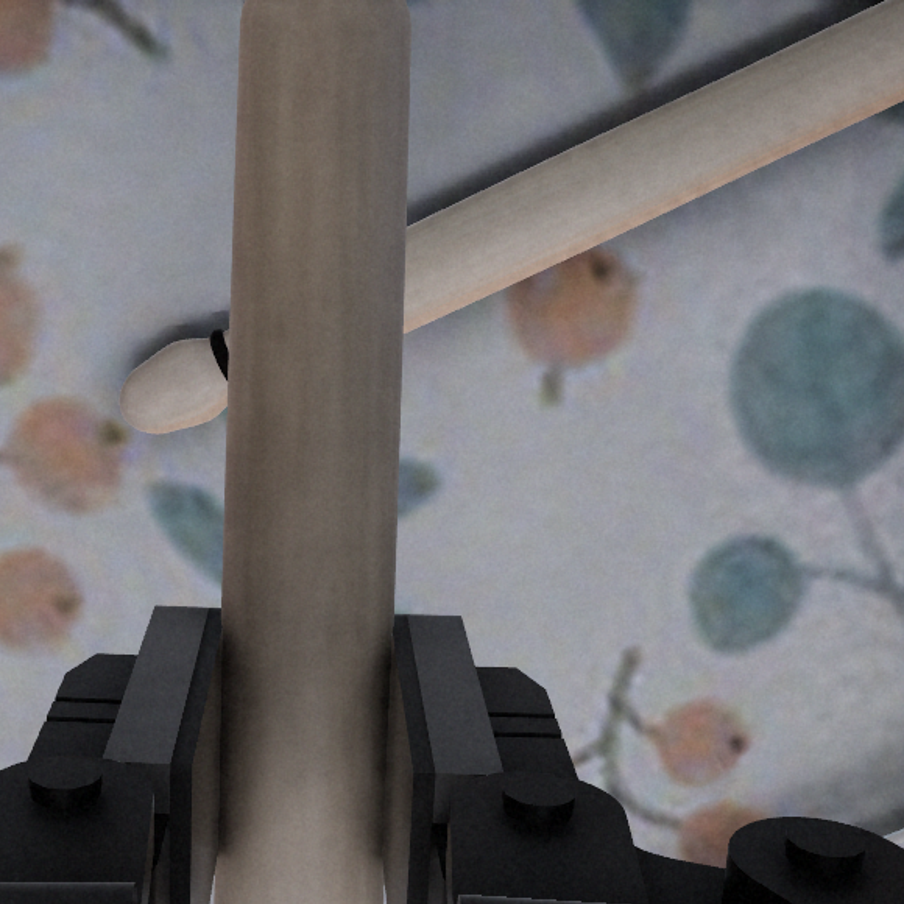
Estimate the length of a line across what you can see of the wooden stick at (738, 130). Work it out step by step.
True span ≈ 1.5 cm
Opposite edges: (715, 81), (757, 169)
Apparent span = sqrt((757 - 715)^2 + (169 - 81)^2) = 98 px
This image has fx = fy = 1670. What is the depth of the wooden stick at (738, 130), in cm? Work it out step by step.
Depth = focal length * true span / apparent span = 1670 * 1.5 / 98 = 25.6 cm
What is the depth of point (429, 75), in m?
0.261
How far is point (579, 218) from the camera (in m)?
0.254
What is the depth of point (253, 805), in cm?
14.8
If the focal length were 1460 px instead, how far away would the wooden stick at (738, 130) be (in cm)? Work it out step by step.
Depth = focal length * true span / apparent span = 1460 * 1.5 / 98 = 22.3 cm
